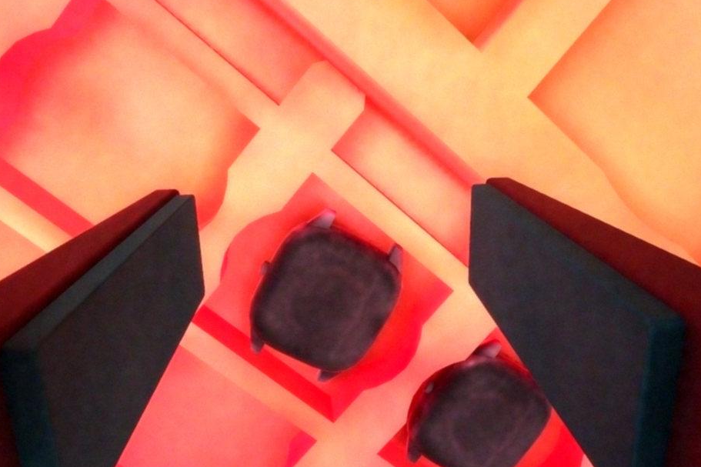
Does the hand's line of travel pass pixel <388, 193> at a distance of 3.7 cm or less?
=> Yes.
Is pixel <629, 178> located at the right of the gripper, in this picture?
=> Yes.
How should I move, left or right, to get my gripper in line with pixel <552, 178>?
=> Right, judging by the image.
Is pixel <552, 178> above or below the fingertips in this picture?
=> In the picture, pixel <552, 178> is above the fingertips.
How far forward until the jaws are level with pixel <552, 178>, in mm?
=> 23 mm or so.
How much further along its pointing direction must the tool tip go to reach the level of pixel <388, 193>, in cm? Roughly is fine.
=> Roughly 8 cm.
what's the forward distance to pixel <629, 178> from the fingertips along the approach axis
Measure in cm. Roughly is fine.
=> Estimated 4 cm.
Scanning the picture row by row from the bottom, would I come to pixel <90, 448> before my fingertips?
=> Yes.
